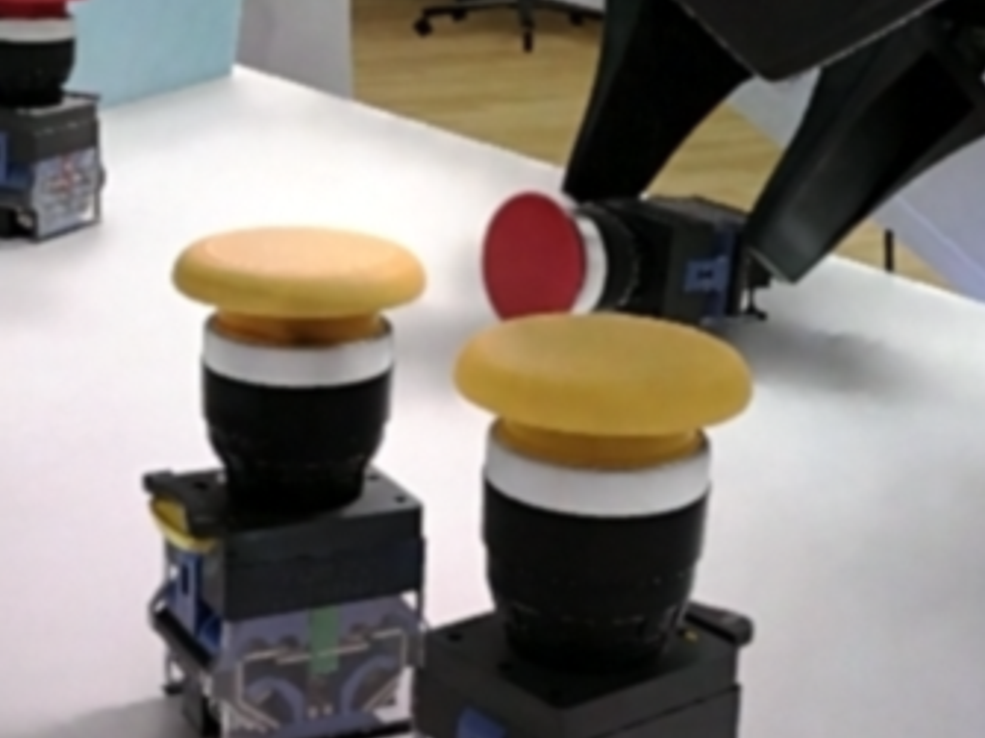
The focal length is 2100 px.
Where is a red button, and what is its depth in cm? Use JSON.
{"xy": [33, 183], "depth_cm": 61.1}
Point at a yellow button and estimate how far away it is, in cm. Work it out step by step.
Location: (601, 463)
Endpoints: (423, 632), (737, 674)
Apparent size = √((737 - 423)² + (674 - 632)²) = 317 px
Real size ≈ 4.1 cm
Distance = focal length × real size / apparent size = 2100 × 4.1 / 317 = 27.2 cm
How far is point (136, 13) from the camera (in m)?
0.832
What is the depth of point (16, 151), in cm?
61.2
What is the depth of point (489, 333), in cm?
26.9
